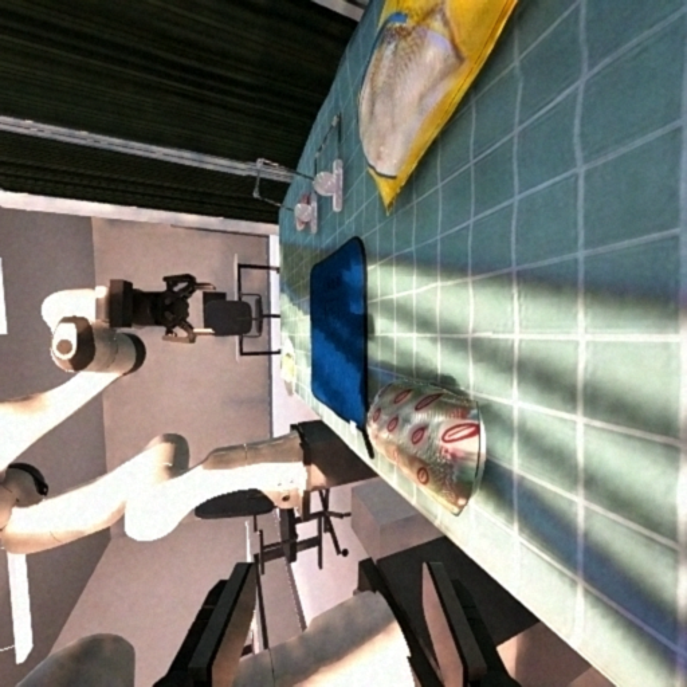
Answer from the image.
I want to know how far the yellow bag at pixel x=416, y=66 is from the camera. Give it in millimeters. roughly 222mm
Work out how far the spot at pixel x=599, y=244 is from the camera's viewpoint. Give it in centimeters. roughly 15.3cm
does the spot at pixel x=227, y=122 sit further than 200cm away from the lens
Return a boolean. false
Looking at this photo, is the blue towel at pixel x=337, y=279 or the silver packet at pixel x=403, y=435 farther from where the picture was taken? the blue towel
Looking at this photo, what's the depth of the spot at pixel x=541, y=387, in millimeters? roughly 183mm
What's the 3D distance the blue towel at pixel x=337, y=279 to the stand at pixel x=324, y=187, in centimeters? roughly 15.1cm
